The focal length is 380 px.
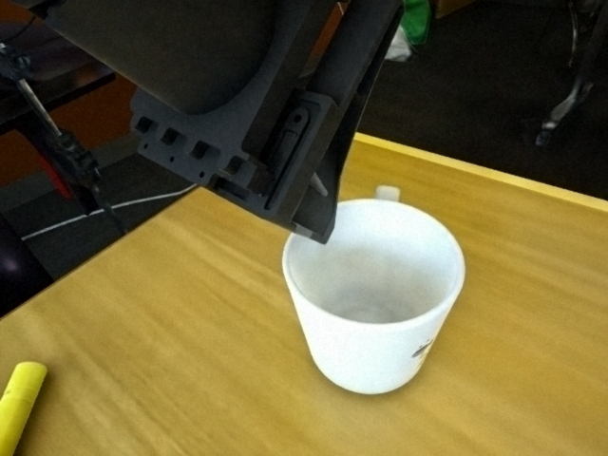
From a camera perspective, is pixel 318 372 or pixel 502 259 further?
pixel 502 259

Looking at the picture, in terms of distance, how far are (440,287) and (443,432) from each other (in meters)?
0.08

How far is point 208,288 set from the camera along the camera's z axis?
311 millimetres

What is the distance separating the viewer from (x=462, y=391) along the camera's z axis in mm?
234

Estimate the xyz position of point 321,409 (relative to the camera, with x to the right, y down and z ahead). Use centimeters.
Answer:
(1.1, 11.1, 23.2)

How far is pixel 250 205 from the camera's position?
0.14 meters

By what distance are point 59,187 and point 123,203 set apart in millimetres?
1244

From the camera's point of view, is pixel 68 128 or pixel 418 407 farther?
pixel 68 128

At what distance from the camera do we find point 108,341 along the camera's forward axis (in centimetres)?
28.0

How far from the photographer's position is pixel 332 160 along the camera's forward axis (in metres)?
0.18

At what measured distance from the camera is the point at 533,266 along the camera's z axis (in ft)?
0.99

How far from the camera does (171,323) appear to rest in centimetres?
28.8

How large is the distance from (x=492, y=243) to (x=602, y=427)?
0.15m

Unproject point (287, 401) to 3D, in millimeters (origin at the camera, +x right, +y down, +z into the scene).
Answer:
(-10, 108, 238)

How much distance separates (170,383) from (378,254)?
6.42 inches

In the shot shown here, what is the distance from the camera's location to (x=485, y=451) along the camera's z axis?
209mm
